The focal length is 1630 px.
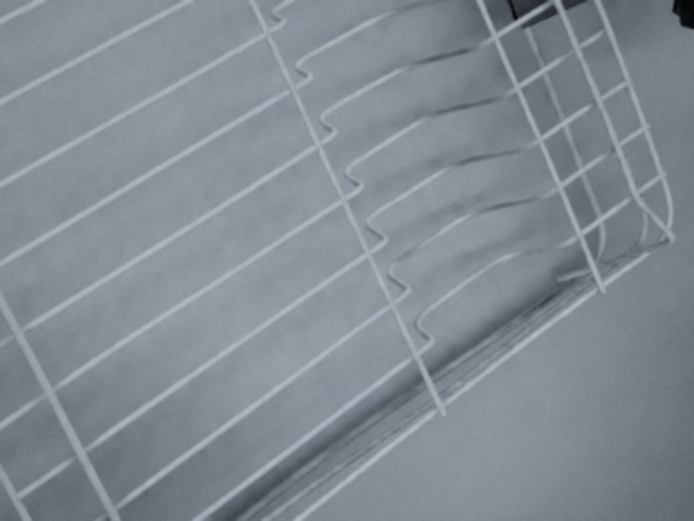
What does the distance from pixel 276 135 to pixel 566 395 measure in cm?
21.8

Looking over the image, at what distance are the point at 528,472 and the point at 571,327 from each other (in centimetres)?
8.7

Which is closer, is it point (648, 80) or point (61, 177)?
point (61, 177)

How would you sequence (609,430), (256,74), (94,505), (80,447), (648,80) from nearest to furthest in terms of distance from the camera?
(80,447) < (94,505) < (256,74) < (609,430) < (648,80)

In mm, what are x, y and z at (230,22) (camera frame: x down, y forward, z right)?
(-123, 842, -60)

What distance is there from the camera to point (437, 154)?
34.95 inches

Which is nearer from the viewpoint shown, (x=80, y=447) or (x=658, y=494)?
(x=80, y=447)

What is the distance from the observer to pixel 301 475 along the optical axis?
0.79 meters

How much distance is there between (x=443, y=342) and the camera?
867 millimetres

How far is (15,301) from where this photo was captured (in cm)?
76.0

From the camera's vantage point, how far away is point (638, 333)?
93.1cm

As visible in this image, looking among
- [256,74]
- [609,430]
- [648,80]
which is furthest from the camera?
[648,80]

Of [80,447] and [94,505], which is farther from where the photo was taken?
[94,505]

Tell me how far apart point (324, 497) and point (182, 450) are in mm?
104

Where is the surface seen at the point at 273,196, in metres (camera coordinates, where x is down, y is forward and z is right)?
(-0.033, 0.835, -0.037)

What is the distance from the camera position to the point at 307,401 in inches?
32.37

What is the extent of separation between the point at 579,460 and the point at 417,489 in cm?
10.5

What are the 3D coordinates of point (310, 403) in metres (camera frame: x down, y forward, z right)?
(0.072, 0.823, -0.019)

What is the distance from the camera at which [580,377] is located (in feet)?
2.97

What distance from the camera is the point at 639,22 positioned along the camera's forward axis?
974mm

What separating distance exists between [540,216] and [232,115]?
192mm

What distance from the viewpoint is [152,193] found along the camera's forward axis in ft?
2.63

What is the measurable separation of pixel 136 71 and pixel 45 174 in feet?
0.24
